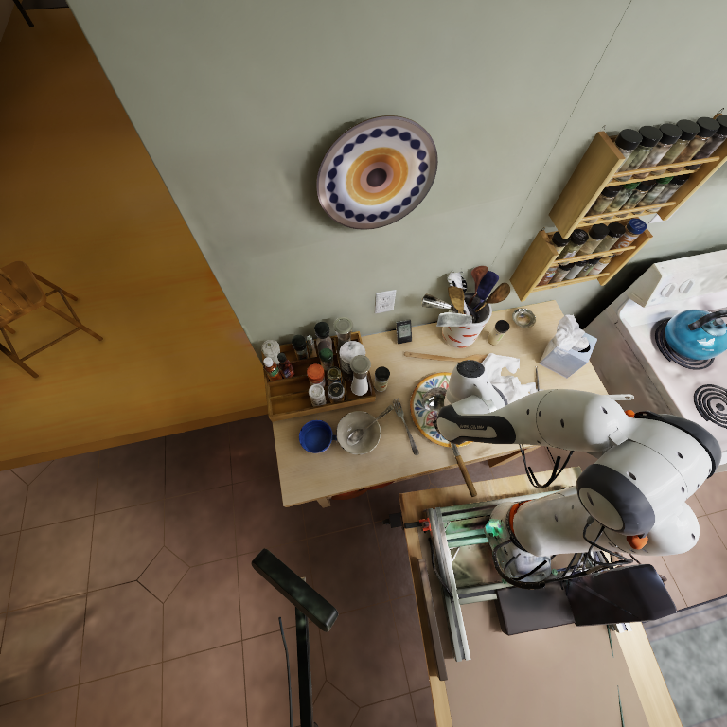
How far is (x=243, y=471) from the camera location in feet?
6.733

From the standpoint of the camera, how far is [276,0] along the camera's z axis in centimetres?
50.3

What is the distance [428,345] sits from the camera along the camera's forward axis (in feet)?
4.536

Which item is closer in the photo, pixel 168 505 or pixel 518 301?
pixel 518 301

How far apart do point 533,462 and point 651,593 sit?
1390mm

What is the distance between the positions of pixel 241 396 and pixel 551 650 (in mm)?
1878

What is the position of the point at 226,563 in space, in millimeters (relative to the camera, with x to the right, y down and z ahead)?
(-699, 1023, 1853)

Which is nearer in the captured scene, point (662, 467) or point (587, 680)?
point (662, 467)

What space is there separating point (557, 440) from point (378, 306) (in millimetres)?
744

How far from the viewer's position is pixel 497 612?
3.433 feet

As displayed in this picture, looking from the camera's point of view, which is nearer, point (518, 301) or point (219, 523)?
point (518, 301)

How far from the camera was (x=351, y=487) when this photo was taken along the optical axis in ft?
3.776

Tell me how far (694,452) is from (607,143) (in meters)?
0.676

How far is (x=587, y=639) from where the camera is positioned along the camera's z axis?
3.371ft

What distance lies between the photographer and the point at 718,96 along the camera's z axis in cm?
80.6

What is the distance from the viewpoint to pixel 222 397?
224.4cm

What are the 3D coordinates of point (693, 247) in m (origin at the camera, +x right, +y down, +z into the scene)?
(1.262, -0.444, 1.387)
